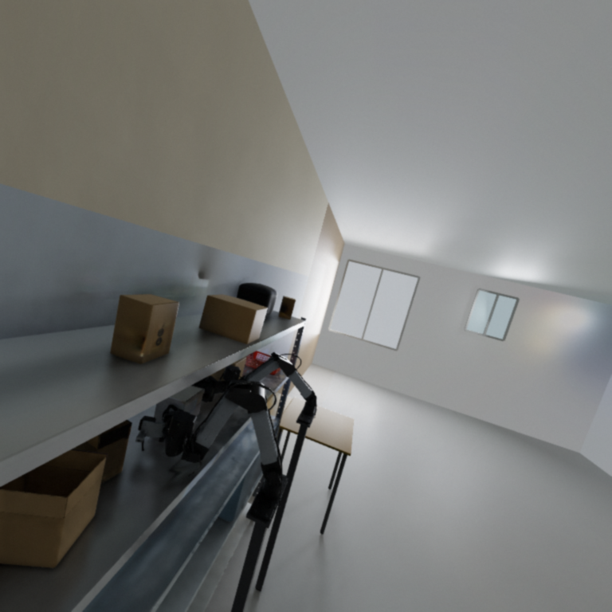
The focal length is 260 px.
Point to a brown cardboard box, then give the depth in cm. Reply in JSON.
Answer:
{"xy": [144, 323], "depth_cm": 61.1}

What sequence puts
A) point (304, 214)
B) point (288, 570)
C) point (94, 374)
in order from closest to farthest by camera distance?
point (94, 374), point (288, 570), point (304, 214)

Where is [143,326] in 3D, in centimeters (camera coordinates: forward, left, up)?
(61.2, 38.7, -4.8)

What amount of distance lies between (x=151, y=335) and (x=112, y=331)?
0.249m

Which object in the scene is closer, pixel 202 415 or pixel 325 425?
pixel 202 415

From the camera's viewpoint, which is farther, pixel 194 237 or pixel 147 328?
pixel 194 237

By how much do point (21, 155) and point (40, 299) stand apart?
0.318 metres

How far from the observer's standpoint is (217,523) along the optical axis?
1.500 m

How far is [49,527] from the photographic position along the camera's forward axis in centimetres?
51.5

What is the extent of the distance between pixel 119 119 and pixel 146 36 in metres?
0.240

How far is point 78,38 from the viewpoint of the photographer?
570 mm

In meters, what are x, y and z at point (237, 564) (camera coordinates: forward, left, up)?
(1.738, 0.464, -1.741)

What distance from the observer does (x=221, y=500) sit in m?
1.220

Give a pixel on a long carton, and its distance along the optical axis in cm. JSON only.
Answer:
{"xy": [238, 324], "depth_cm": 99.8}

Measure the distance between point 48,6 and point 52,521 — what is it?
1.025 m

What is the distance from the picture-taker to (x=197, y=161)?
0.997 metres

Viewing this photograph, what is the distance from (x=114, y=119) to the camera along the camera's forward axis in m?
0.682

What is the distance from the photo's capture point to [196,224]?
1.089 meters

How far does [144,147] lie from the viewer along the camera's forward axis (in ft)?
2.564
